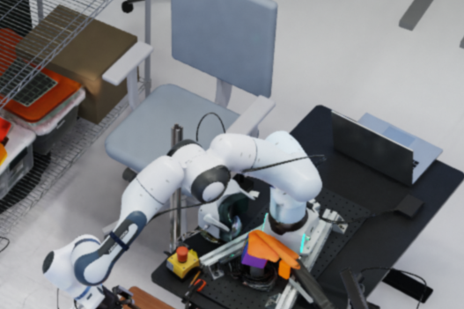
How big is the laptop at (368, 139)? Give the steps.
Actual size ≈ 37.2 cm
Edge pixels: (331, 122), (427, 168)
Apparent size = √((427 - 331)² + (168 - 122)²) = 106 px
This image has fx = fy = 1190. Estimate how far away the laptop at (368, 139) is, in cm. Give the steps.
Distance from the camera = focal length × actual size / apparent size = 1190 × 37.2 / 106 = 417.6 cm
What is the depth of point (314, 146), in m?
4.14
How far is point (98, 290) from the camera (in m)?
3.42
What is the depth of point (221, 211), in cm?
381.0
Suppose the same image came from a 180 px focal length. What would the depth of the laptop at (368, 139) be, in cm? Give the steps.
Distance from the camera = focal length × actual size / apparent size = 180 × 37.2 / 106 = 63.2 cm
